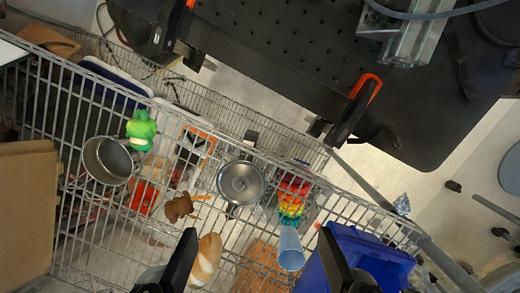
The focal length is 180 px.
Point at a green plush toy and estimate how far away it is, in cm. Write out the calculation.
Position in the image: (141, 133)
Edges: (134, 149), (147, 112)
Size in the image = sqrt((147 - 134)**2 + (149 - 112)**2) = 39 px
Physical size ~ 7.0 cm
Depth = focal length * physical size / size in the image = 180 * 7.0 / 39 = 32.3 cm
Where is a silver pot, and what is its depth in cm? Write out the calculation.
Position in the image: (107, 167)
Edges: (97, 135), (104, 185)
Size in the image = sqrt((104 - 97)**2 + (185 - 135)**2) = 50 px
Physical size ~ 9.5 cm
Depth = focal length * physical size / size in the image = 180 * 9.5 / 50 = 34.2 cm
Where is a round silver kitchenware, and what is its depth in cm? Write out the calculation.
Position in the image: (244, 174)
Edges: (216, 183), (266, 183)
Size in the image = 266 - 216 = 50 px
Physical size ~ 9.7 cm
Depth = focal length * physical size / size in the image = 180 * 9.7 / 50 = 34.9 cm
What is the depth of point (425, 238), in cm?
35.0
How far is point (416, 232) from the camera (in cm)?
36.1
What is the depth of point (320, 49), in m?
0.242
